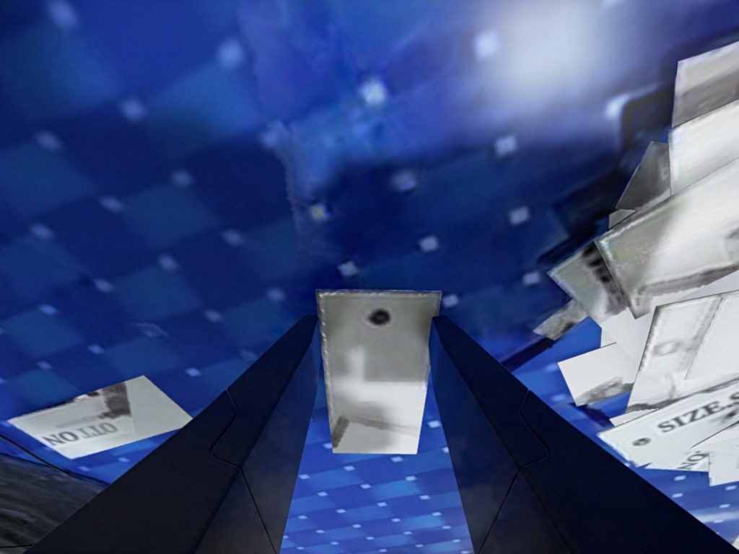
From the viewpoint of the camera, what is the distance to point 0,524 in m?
0.217

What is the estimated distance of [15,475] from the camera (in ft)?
0.642

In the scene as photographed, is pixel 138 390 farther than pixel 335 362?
Yes

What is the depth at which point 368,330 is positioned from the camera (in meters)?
0.108

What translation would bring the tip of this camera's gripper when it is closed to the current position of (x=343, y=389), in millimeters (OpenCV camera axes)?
(-11, 22, 15)

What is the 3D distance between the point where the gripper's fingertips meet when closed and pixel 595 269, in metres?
0.061

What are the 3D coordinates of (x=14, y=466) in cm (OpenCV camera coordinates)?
(-16.8, 8.9, 19.2)

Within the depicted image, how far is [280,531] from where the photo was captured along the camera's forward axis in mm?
80

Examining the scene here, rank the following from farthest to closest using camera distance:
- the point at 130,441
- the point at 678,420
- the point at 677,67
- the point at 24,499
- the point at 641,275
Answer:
1. the point at 24,499
2. the point at 130,441
3. the point at 678,420
4. the point at 641,275
5. the point at 677,67

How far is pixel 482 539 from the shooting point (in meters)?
0.075

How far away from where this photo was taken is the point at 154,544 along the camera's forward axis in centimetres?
4.6

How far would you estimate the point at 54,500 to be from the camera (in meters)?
0.209

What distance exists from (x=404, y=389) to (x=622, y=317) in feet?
0.228

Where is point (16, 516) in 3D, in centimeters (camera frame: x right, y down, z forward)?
(-18.7, 12.8, 21.6)

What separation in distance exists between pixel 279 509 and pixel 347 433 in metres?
0.065

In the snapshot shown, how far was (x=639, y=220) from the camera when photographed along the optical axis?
0.093 m

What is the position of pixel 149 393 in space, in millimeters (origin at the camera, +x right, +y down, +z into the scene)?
(-84, 45, 156)

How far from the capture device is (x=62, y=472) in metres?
0.196

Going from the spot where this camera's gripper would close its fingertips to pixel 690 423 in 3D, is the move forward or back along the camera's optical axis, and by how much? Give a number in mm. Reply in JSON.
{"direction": "forward", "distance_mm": 30}

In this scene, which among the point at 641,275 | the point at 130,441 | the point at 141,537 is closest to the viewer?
the point at 141,537

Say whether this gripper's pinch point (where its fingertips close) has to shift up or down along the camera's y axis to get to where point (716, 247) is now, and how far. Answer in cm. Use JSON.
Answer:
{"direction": "up", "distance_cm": 2.0}

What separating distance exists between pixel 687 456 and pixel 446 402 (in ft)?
0.521

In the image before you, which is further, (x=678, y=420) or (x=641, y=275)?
(x=678, y=420)

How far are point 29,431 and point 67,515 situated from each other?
0.078 metres

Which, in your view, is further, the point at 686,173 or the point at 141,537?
the point at 686,173

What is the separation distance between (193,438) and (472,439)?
4.9 centimetres

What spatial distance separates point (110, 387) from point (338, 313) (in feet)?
0.351
